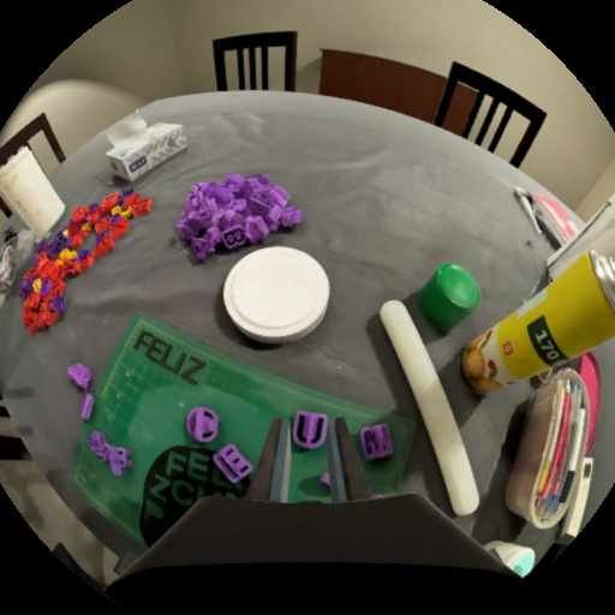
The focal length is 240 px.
depth of the white round lid at (297, 293)
A. 17 inches
B. 9 inches
B
Which lies nearer to the arm's fingertips, the green cap at (463, 296) or the white rolling pin at (449, 465)?
A. the green cap
B. the white rolling pin
B
What distance lies between the spot at (131, 512) and the tips of the gripper?
A. 4 inches
B. 2 inches
C. 8 inches
C
Is the white round lid at (297, 293) on the gripper's line, within 0.84 inches?
A. Yes
B. No
B
How far left or right of the fingertips is the spot at (392, 381)?
A. 3 inches to the right
B. 3 inches to the left
A
How far forward must the end effector still travel before its fingertips draw even with the spot at (392, 381)?
A. 4 inches
B. 7 inches
A
How much further along its pointing direction must the tool tip go to reach the level of the spot at (77, 332)?
A. 9 inches
B. 4 inches
B
Which way must you shift to be aligned with the spot at (77, 332): left or right?
A. left
B. right
A
